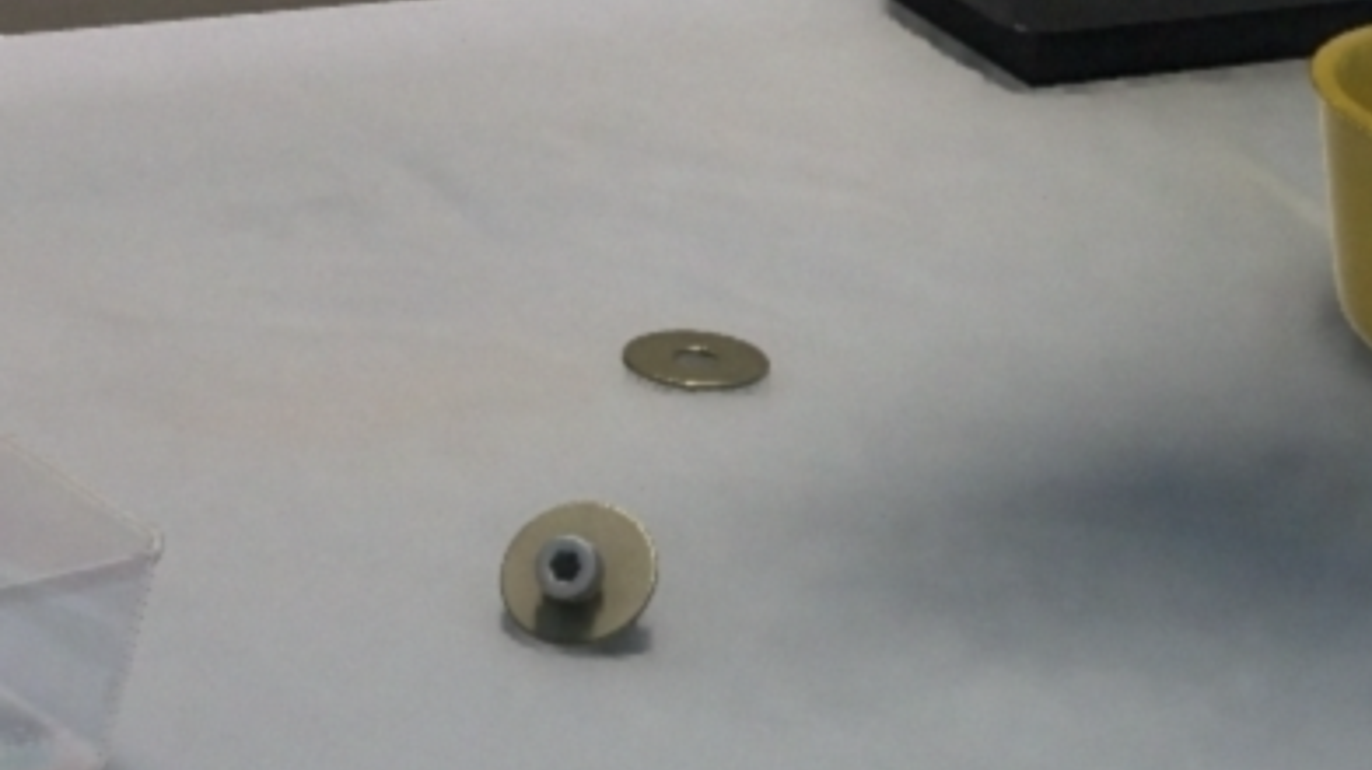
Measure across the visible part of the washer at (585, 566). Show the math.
Physical size: about 3.2 cm
Edge pixels: (523, 629), (634, 518)
Size in the image = sqrt((634 - 523)^2 + (629 - 518)^2) = 157 px
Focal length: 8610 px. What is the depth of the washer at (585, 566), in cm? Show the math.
Depth = focal length * physical size / size in the image = 8610 * 3.2 / 157 = 175.5 cm
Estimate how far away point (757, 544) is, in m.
1.794
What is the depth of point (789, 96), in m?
2.057
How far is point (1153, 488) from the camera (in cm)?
184.8
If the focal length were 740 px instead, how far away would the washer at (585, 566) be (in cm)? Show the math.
Depth = focal length * physical size / size in the image = 740 * 3.2 / 157 = 15.1 cm
